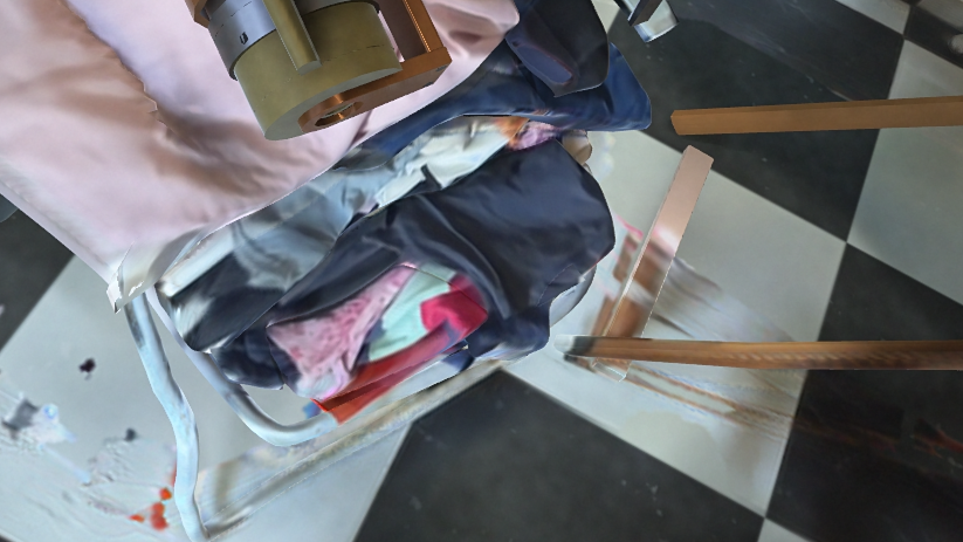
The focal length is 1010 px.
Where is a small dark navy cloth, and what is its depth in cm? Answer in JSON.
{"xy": [576, 62], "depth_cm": 80.2}
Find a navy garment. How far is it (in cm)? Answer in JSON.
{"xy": [502, 261], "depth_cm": 86.9}
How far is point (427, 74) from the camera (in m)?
0.390
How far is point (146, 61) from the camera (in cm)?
69.5
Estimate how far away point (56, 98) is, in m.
0.674
